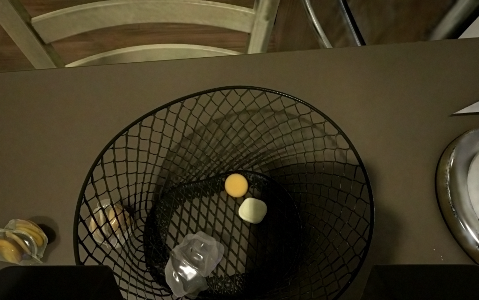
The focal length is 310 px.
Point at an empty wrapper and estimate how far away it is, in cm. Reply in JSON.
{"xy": [189, 264], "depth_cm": 28.2}
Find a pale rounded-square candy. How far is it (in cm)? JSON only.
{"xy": [253, 206], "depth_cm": 30.3}
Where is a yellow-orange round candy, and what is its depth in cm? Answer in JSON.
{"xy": [233, 181], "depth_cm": 31.5}
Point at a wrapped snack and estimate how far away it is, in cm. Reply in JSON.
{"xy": [32, 245], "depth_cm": 26.2}
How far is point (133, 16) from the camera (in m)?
0.559
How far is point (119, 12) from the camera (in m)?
0.547
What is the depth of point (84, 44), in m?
1.543
